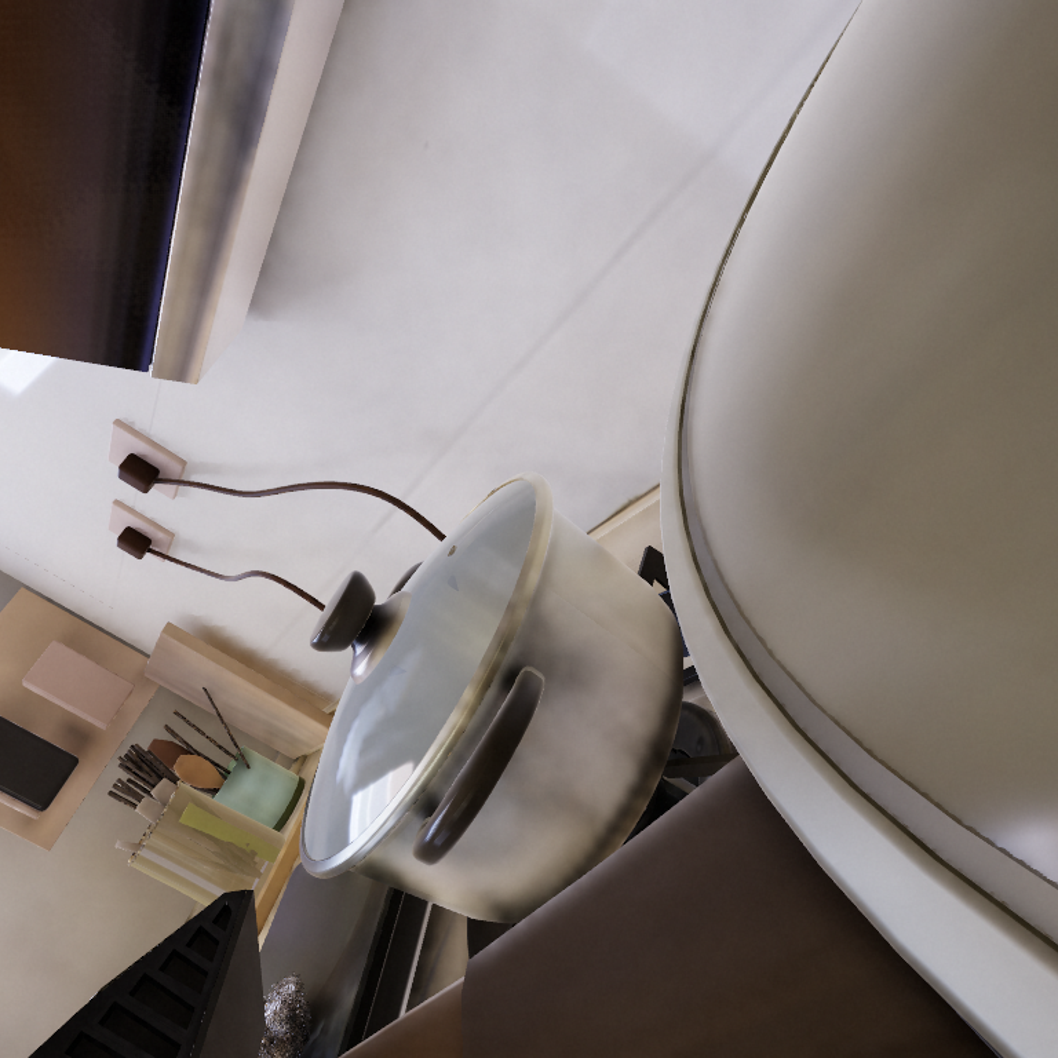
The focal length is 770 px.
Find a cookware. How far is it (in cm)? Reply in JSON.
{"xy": [387, 756], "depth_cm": 29.9}
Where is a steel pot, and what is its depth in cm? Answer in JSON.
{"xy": [571, 765], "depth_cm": 29.4}
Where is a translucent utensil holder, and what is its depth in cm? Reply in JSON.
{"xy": [192, 863], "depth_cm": 108.2}
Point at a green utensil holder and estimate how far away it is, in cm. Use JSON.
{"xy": [269, 783], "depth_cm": 125.9}
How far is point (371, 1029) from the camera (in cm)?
51.6
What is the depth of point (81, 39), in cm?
33.4
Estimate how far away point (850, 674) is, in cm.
7.0
